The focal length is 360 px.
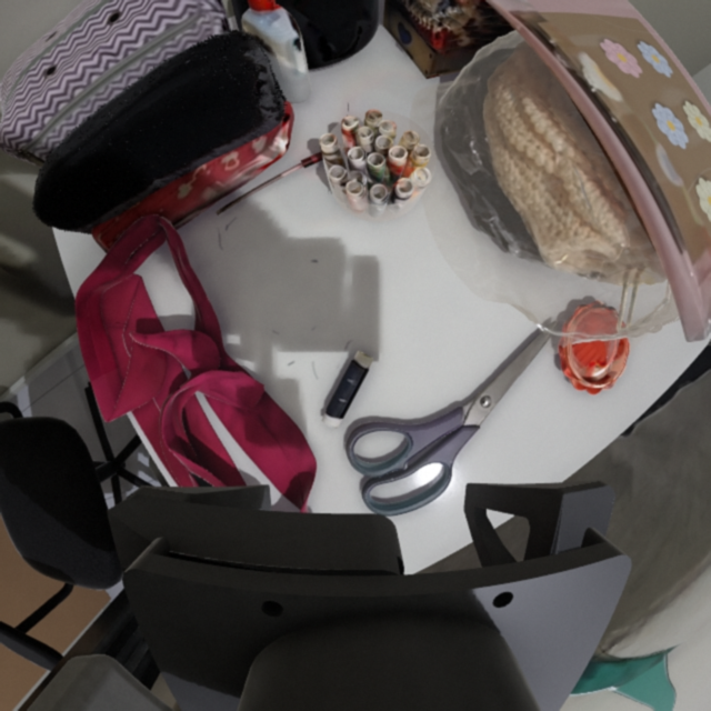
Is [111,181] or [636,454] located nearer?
[111,181]

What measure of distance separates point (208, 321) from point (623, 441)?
3.191 feet

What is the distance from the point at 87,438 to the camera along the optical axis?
3.383 feet

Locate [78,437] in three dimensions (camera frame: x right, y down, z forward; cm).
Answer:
(-59.2, 17.4, 59.5)

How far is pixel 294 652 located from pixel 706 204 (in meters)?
0.300

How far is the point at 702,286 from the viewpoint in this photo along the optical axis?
14.4 cm

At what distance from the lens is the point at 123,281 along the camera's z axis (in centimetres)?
27.4

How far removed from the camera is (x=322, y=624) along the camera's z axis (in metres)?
0.049

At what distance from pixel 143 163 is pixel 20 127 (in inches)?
5.06

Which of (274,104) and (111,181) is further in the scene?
(274,104)

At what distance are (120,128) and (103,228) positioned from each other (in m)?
0.089

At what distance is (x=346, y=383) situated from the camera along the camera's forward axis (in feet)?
0.874

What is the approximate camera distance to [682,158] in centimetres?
14.0

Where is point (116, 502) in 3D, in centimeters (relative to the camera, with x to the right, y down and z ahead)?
(-79.3, 48.7, 93.8)

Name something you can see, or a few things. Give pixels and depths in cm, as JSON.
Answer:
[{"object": "black furry pouch", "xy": [181, 116], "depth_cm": 18.2}, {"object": "office chair", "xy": [48, 473], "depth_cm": 55.1}, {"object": "magenta fabric", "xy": [113, 337], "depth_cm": 27.6}, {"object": "black thread spool", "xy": [340, 409], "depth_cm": 26.7}]

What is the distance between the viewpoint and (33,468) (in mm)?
551

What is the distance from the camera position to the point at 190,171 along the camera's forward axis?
233 mm

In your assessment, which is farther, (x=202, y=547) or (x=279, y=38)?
(x=279, y=38)
